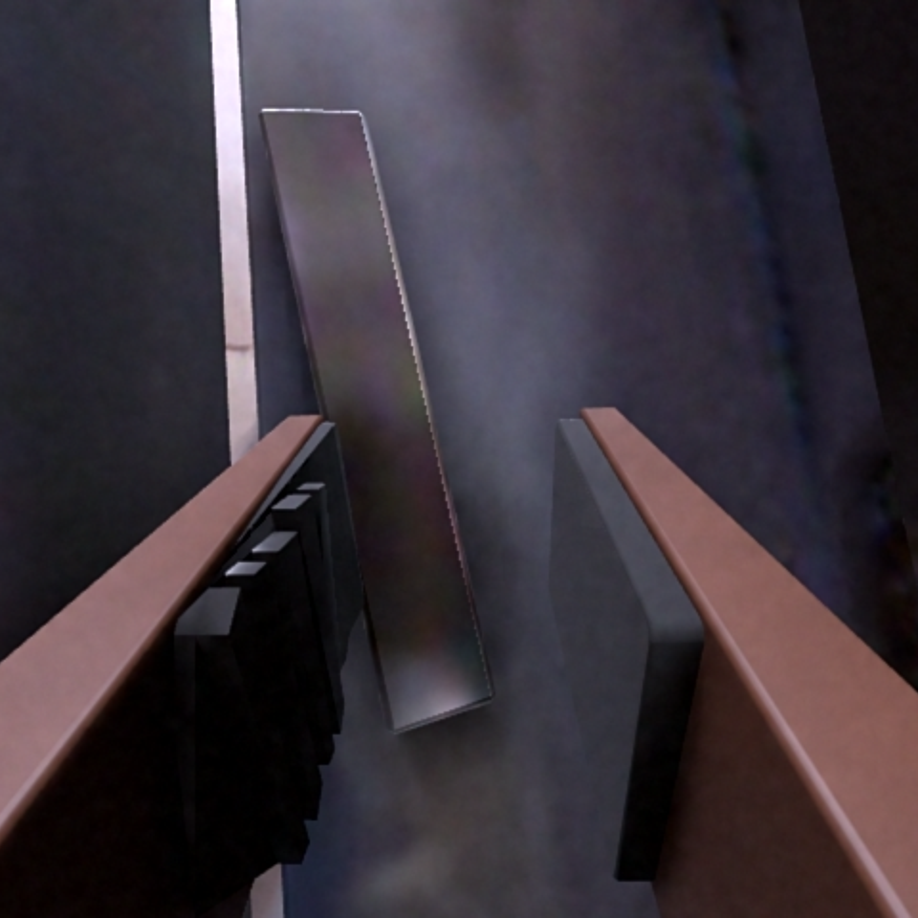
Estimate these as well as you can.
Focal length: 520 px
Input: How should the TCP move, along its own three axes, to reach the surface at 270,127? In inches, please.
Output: 1.2 in left, 1.9 in up and 1.5 in forward
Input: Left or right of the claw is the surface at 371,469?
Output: Left
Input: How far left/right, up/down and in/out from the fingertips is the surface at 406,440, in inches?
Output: 0.3 in left, 0.2 in up and 0.6 in forward
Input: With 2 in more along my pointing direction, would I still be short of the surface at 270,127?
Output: No
